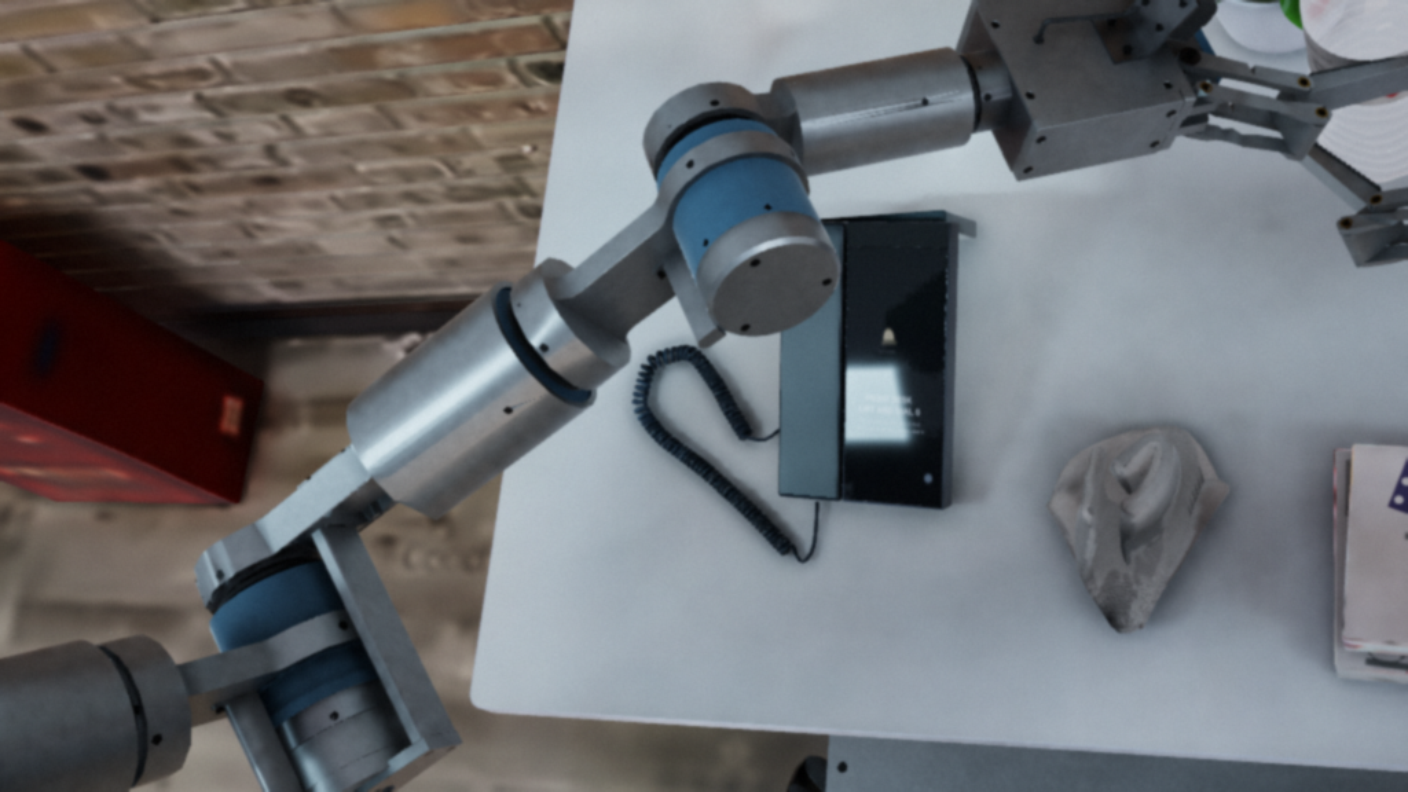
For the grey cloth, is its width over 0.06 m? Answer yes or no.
yes
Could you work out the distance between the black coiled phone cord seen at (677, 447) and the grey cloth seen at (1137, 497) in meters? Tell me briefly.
approx 0.348 m
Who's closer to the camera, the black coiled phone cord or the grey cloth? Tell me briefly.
Looks like the grey cloth.
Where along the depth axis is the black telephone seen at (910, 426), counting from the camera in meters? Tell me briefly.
Looks like 1.109 m.
